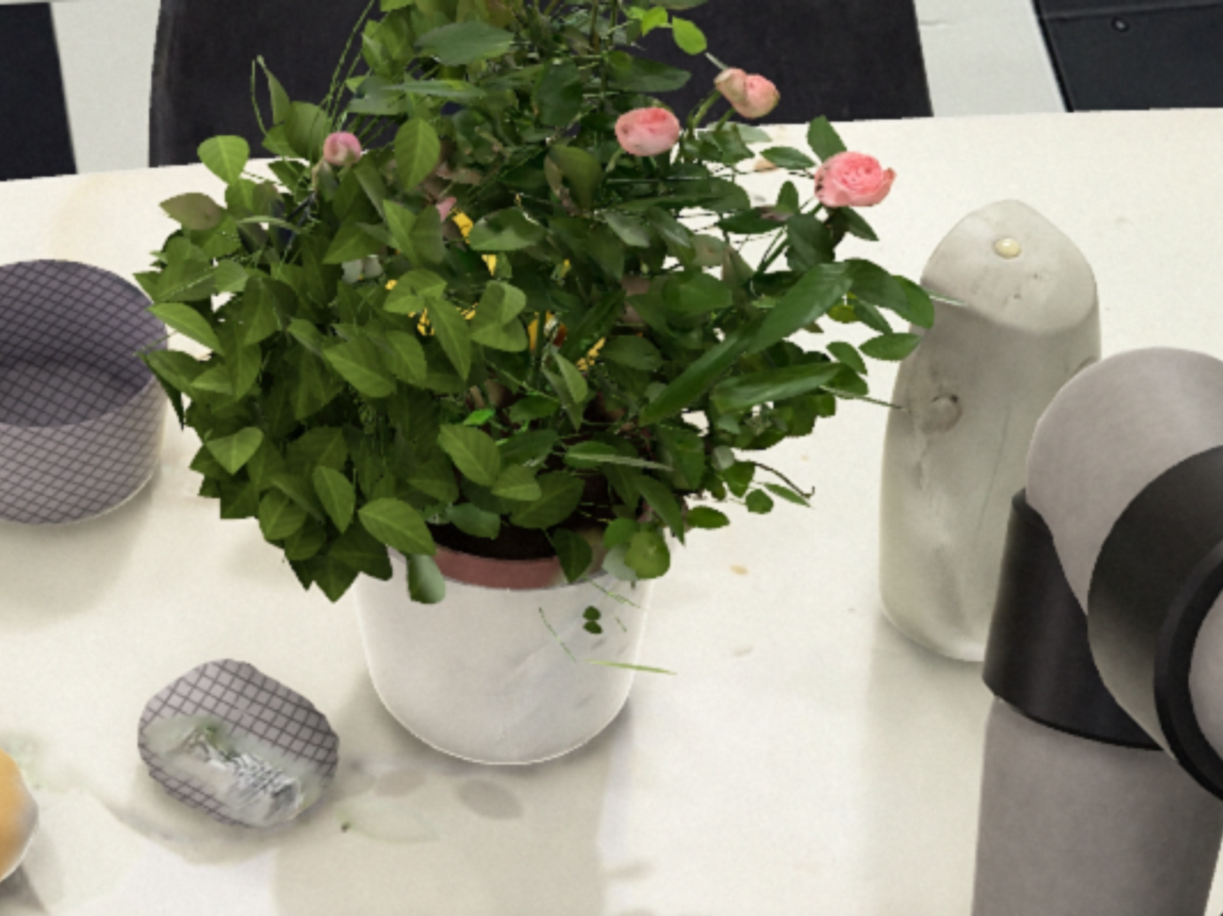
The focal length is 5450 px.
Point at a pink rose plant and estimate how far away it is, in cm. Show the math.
Pixel: (473, 441)
Endpoints: (200, 437), (839, 136)
Size in the image = sqrt((839 - 200)^2 + (437 - 136)^2) = 706 px
Actual size ≈ 27.1 cm
Distance from the camera = focal length * actual size / size in the image = 5450 * 27.1 / 706 = 209.2 cm
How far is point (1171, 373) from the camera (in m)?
1.64
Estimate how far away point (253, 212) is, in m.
2.18
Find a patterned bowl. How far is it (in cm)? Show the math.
Pixel: (44, 398)
Endpoints: (43, 259), (43, 525)
Size in the image = 525 - 259 = 266 px
Actual size ≈ 12.1 cm
Distance from the camera = focal length * actual size / size in the image = 5450 * 12.1 / 266 = 247.9 cm
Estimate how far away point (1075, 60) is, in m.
3.73
